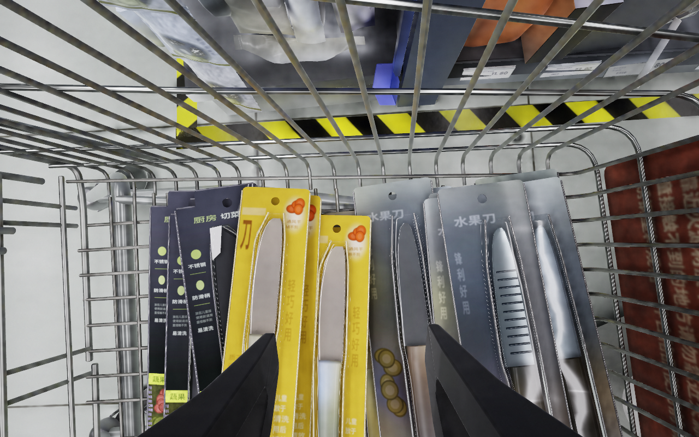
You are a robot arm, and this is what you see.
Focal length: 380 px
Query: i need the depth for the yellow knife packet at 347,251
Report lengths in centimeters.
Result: 35.0cm.
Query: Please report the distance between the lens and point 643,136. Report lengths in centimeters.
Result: 81.8cm.
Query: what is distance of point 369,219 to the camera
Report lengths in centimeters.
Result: 35.7cm.
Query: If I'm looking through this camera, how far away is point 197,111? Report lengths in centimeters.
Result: 24.2cm.
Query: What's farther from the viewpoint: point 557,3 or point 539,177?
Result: Point 557,3.
